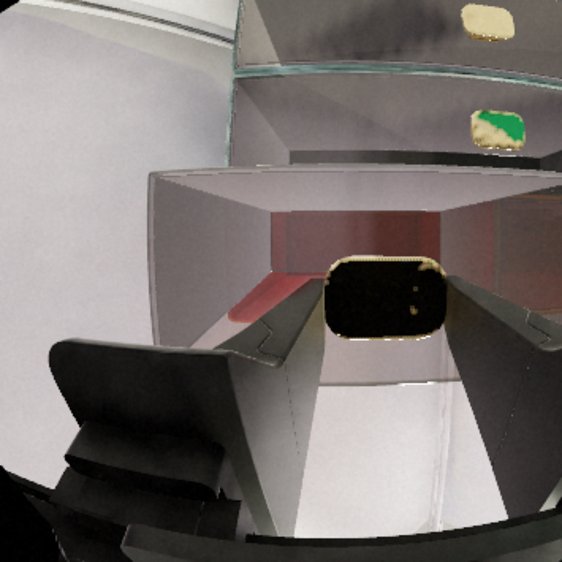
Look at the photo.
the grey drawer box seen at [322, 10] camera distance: 198 millimeters
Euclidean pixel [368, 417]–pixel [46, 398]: 485 millimeters
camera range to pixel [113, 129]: 325 millimeters
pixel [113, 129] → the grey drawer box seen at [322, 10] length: 227 millimeters
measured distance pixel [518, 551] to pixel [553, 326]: 52 millimeters
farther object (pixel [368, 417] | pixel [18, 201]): pixel [368, 417]
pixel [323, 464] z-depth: 546 millimeters
